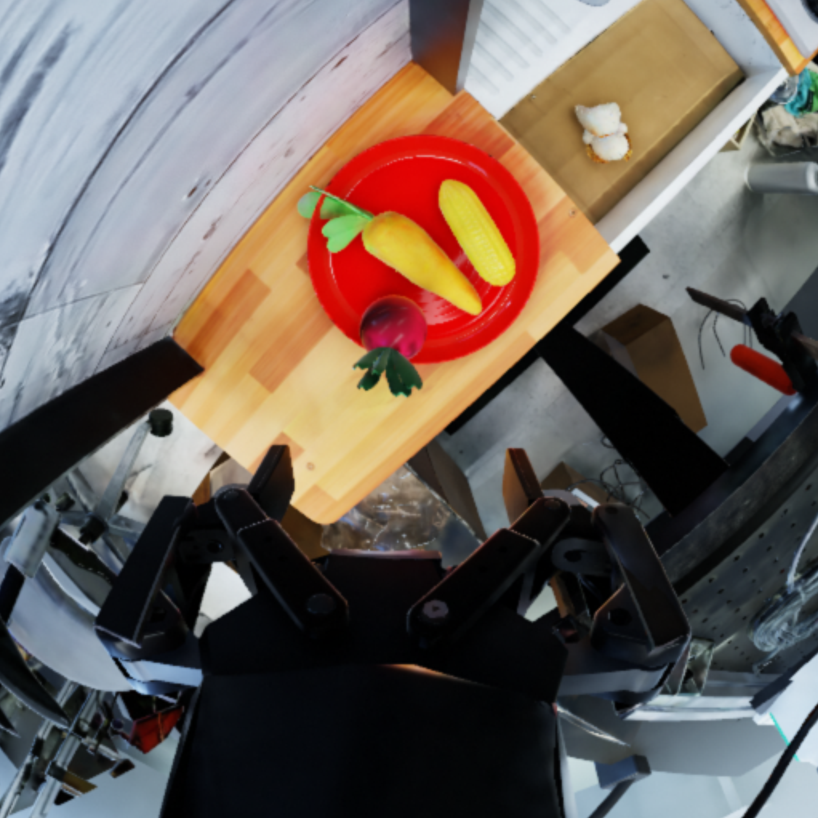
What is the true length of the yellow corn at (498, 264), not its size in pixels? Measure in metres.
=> 0.092 metres
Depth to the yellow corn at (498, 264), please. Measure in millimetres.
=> 328 millimetres
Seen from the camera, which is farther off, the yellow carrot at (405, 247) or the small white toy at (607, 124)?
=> the small white toy
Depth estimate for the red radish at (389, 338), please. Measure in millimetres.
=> 325 millimetres
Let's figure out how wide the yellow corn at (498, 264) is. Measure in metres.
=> 0.030 metres
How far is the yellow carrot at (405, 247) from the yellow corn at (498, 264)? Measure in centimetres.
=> 7.1 centimetres
